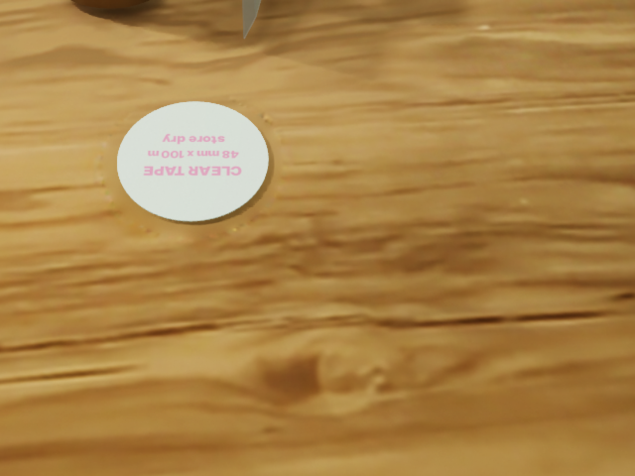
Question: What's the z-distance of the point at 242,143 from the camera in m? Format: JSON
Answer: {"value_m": 0.622}

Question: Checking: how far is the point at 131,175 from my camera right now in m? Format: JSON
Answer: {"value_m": 0.609}

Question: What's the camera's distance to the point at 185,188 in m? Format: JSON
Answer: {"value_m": 0.605}

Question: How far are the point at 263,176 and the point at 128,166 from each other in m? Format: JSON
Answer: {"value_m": 0.068}

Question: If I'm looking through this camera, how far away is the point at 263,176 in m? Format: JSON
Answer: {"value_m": 0.611}

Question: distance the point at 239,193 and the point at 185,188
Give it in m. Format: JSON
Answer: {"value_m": 0.027}

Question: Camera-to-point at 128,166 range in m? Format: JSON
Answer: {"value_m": 0.612}

